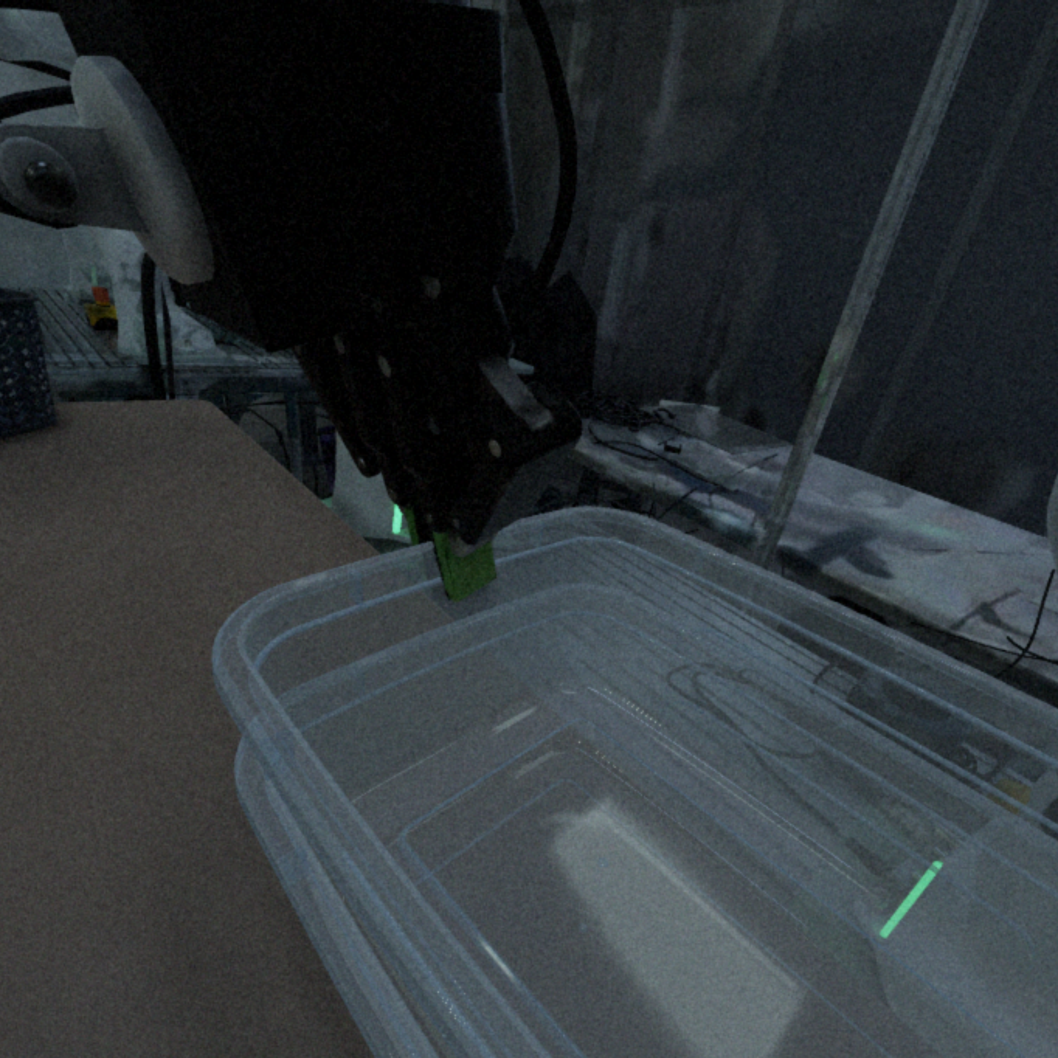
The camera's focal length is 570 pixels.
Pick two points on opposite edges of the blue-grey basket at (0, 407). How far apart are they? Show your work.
Physical span ≈ 14.3 cm
Edge pixels: (21, 291), (21, 433)
Span in the image = 433 − 291 = 142 px
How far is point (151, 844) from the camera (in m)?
0.263
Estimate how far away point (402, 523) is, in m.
0.782
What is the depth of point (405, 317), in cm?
16.0
